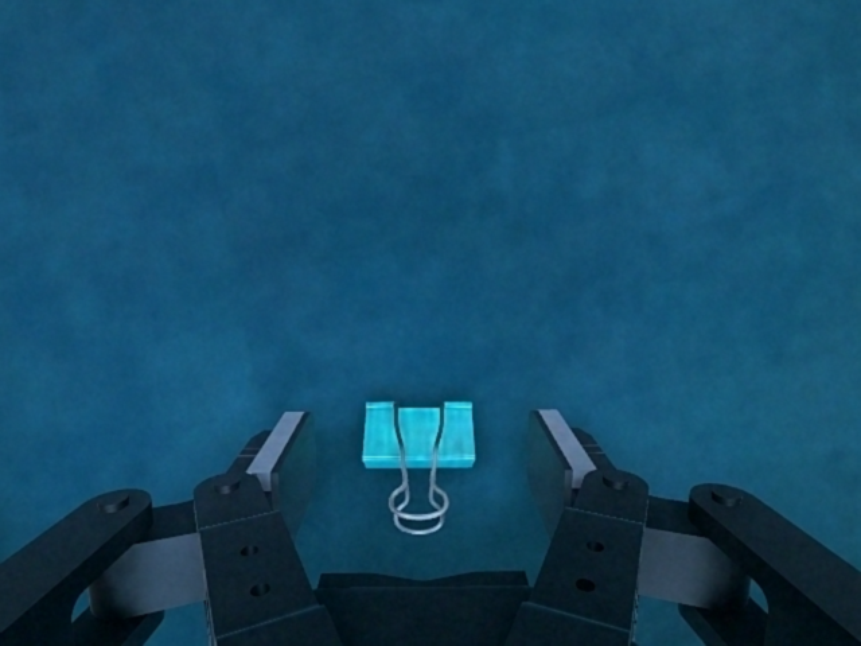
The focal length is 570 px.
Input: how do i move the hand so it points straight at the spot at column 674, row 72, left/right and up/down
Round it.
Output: Right 8 cm, up 10 cm
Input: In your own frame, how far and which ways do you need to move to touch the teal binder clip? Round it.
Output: Right 1 cm, up 0 cm, forward 1 cm
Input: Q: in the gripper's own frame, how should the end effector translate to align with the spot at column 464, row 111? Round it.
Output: Right 1 cm, up 9 cm
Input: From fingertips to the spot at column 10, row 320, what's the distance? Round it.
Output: 13 cm
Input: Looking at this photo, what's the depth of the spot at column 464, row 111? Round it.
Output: 18 cm
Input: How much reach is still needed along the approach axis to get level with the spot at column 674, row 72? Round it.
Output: 5 cm
